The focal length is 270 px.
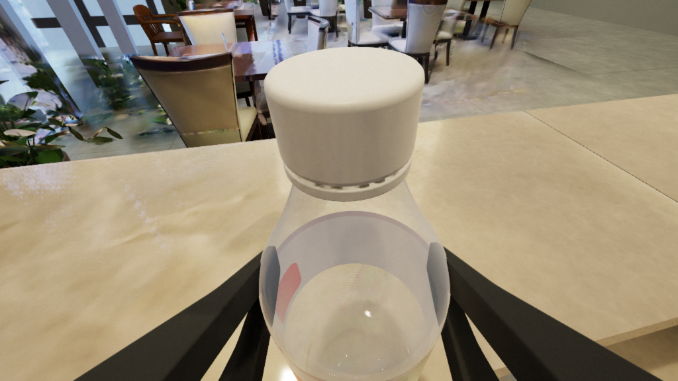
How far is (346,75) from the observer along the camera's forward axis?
0.161 feet

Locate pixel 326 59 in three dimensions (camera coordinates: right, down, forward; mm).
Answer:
(-3, -27, 57)

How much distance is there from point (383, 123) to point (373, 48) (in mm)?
26

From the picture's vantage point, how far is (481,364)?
83 millimetres

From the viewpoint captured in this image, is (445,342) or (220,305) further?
(445,342)

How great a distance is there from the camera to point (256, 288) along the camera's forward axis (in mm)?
87

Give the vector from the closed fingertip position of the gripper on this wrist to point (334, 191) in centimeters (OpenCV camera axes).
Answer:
(-0.6, -2.6, -5.6)

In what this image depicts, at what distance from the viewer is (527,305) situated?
63mm

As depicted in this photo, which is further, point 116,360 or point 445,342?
point 445,342

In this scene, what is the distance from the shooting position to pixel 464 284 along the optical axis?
75mm

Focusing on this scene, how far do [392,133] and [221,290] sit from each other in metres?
0.06

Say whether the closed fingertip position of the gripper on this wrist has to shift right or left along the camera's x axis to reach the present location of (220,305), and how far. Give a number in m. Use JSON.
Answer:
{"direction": "left", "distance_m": 0.035}

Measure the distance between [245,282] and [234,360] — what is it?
0.03 m

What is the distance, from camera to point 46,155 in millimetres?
1101

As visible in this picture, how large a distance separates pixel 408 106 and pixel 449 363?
8.8 cm

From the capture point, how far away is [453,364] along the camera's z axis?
0.284ft

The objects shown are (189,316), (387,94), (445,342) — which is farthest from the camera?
(445,342)

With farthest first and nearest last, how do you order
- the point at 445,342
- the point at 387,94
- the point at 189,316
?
the point at 445,342 > the point at 189,316 > the point at 387,94

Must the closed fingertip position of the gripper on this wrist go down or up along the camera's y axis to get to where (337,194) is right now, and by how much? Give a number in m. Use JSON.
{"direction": "up", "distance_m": 0.026}

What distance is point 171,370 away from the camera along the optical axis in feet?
0.16

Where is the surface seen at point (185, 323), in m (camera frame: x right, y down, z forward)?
(-0.034, 0.030, 0.061)

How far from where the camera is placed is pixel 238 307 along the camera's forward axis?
0.243 feet

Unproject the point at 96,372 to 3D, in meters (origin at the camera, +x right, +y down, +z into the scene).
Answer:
(-0.043, 0.032, 0.049)

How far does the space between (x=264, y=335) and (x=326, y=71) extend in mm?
87

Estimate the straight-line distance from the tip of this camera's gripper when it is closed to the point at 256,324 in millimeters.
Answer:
42

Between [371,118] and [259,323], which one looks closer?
[371,118]

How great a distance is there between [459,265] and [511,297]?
0.02 m
